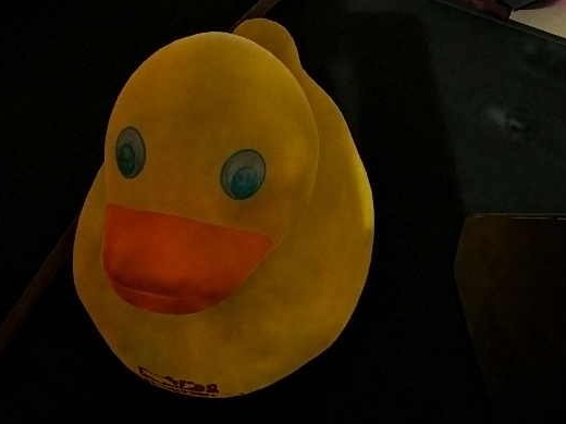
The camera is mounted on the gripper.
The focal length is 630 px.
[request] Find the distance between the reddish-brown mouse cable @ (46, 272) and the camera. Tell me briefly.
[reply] I'd estimate 0.140 metres.
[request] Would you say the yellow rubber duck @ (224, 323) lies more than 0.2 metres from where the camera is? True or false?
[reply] False.
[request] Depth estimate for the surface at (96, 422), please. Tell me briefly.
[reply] Somewhere near 0.129 metres.
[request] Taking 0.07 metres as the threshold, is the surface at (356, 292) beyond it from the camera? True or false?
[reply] True.
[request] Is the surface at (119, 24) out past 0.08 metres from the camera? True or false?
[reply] True.
